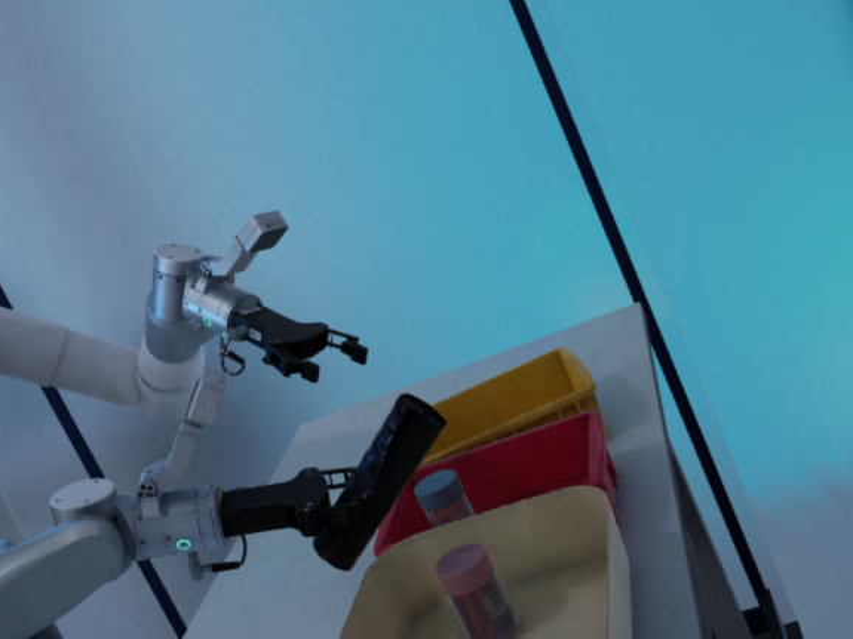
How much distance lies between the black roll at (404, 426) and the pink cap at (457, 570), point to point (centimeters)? 13.8 centimeters.
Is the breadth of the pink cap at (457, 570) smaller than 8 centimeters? Yes.
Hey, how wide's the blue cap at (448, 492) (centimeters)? 4.9 centimeters.
